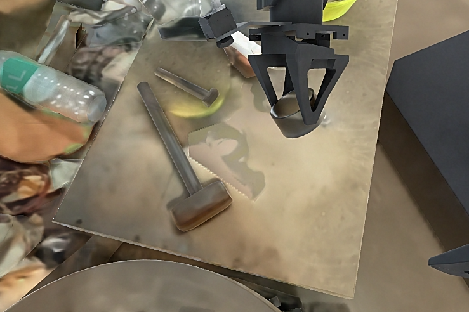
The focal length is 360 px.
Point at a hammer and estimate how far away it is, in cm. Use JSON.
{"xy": [213, 204], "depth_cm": 55.8}
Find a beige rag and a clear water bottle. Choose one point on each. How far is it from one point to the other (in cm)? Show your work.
Beige rag: at (7, 253), depth ≈ 55.8 cm
Clear water bottle: at (19, 69), depth ≈ 71.4 cm
Offset across the image ≈ 32.2 cm
Depth offset = 71.4 - 55.8 = 15.6 cm
Distance = √(offset across the image² + depth offset²) = √(32.2² + 15.6²) = 35.8 cm
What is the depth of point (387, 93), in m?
0.84
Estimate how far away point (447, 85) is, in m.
0.83
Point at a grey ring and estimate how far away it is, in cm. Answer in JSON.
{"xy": [285, 106], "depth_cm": 43.1}
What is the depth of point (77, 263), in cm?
84.4
